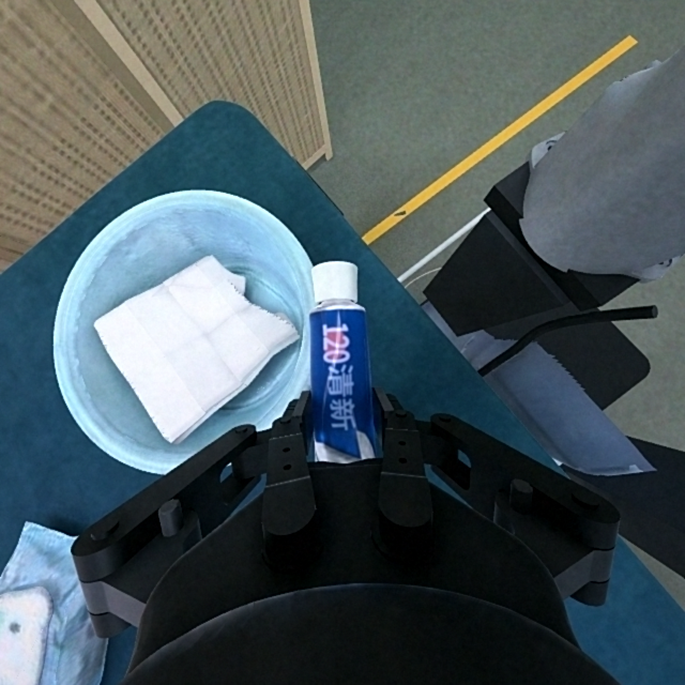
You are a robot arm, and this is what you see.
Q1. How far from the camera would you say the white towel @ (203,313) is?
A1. around 0.259 meters

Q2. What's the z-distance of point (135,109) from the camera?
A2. around 0.580 meters

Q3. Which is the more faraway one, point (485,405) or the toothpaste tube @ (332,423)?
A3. point (485,405)

